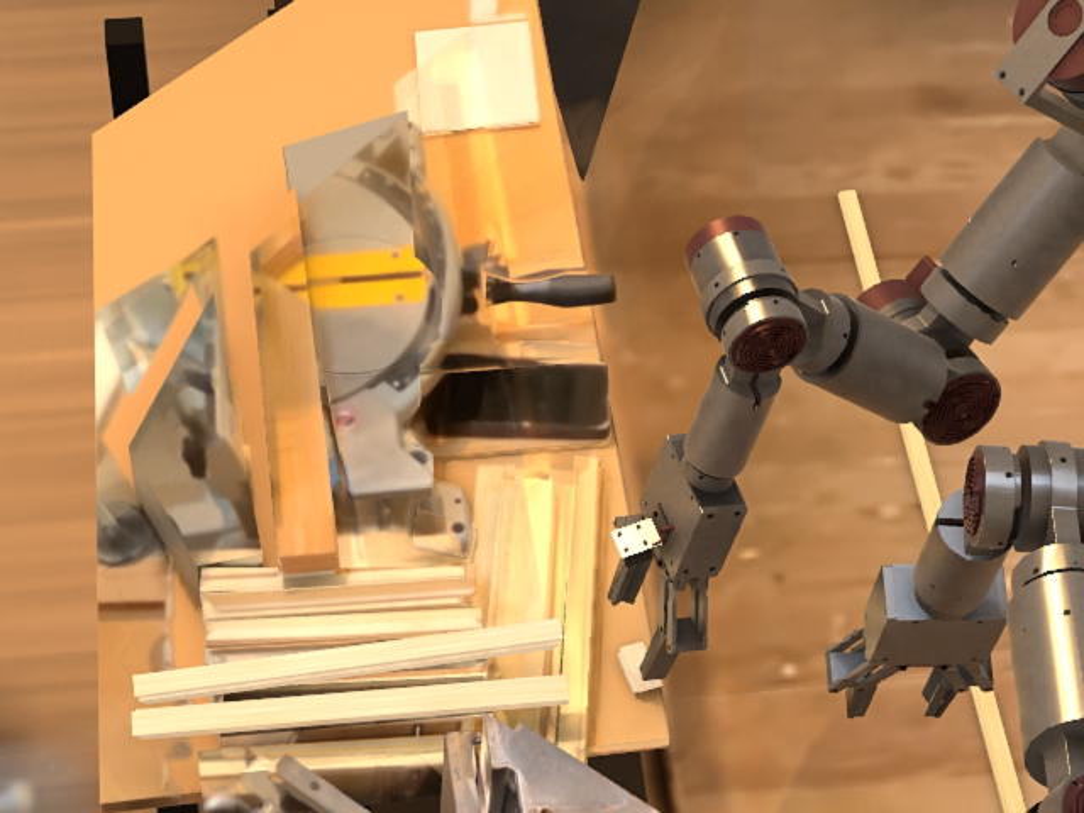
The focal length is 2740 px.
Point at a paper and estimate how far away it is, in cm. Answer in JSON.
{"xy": [498, 75], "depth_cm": 278.9}
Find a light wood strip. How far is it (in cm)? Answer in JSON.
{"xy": [351, 661], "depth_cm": 219.4}
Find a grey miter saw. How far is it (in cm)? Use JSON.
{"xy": [315, 312], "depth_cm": 246.0}
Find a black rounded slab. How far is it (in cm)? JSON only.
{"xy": [481, 414], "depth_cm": 247.7}
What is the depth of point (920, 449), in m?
3.52
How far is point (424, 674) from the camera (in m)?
2.21
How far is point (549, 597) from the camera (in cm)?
233.1
